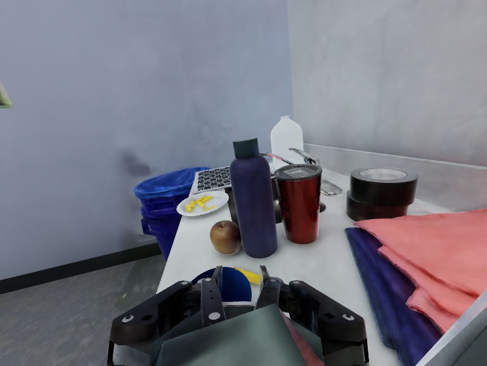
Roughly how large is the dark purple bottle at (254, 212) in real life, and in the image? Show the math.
True size ≈ 22.2 cm
Edges: (245, 138), (260, 258)
Size in pixels = √((260 - 245)² + (258 - 138)²) = 121 px
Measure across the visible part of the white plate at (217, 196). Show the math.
True size ≈ 17.3 cm
Edges: (176, 210), (228, 197)
Size in pixels = √((228 - 176)² + (210 - 197)²) = 54 px
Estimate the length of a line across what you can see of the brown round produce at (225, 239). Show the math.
True size ≈ 6.7 cm
Edges: (225, 220), (225, 254)
Size in pixels = 254 - 220 = 34 px
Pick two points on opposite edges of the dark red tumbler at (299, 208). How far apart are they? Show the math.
True size ≈ 7.4 cm
Edges: (280, 211), (319, 207)
Size in pixels = √((319 - 280)² + (211 - 207)²) = 39 px
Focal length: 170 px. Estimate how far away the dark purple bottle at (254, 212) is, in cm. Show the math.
Depth = focal length × true size / size in pixels = 170 × 22.2 / 121 = 31.2 cm
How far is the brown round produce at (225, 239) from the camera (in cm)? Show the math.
Depth = focal length × true size / size in pixels = 170 × 6.7 / 34 = 33.5 cm
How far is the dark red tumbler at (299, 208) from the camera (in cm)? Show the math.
Depth = focal length × true size / size in pixels = 170 × 7.4 / 39 = 32.3 cm
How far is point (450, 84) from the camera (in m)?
0.344
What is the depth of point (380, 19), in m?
0.444
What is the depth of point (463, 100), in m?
0.332
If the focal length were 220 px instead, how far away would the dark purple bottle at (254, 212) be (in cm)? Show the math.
Depth = focal length × true size / size in pixels = 220 × 22.2 / 121 = 40.4 cm
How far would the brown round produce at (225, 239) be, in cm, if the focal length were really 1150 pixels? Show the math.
Depth = focal length × true size / size in pixels = 1150 × 6.7 / 34 = 226.6 cm
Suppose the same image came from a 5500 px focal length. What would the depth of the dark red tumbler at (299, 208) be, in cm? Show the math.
Depth = focal length × true size / size in pixels = 5500 × 7.4 / 39 = 1043.6 cm
